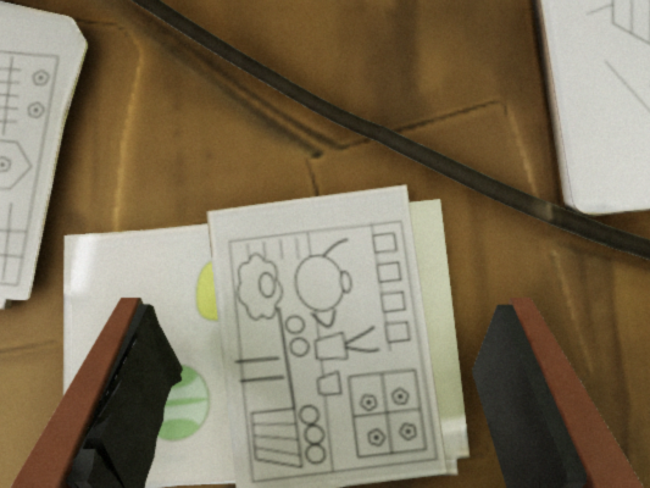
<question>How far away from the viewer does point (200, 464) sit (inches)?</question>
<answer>4.7 inches</answer>
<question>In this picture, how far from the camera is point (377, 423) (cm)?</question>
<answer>11.9 centimeters</answer>
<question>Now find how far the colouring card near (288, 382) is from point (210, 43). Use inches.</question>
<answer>3.7 inches</answer>
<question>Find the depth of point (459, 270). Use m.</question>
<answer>0.126 meters</answer>
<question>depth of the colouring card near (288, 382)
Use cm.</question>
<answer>12.0 centimeters</answer>
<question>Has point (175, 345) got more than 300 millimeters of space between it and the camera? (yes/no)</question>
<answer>No</answer>
